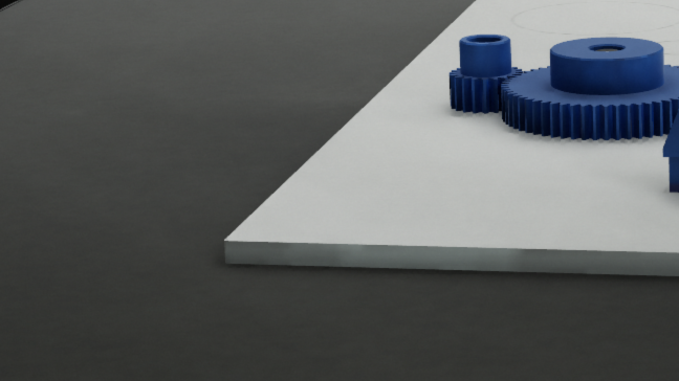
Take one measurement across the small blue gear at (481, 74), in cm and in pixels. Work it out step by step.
Physical size ≈ 2.2 cm
Endpoints: (449, 74), (521, 74)
Size in pixels = 521 − 449 = 72 px
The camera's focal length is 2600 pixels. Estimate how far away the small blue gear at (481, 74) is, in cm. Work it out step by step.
Depth = focal length × physical size / size in pixels = 2600 × 2.2 / 72 = 79.4 cm
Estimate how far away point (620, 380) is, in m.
0.550
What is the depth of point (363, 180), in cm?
70.2
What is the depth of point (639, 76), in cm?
75.0
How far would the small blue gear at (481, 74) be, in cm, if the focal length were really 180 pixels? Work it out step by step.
Depth = focal length × physical size / size in pixels = 180 × 2.2 / 72 = 5.5 cm
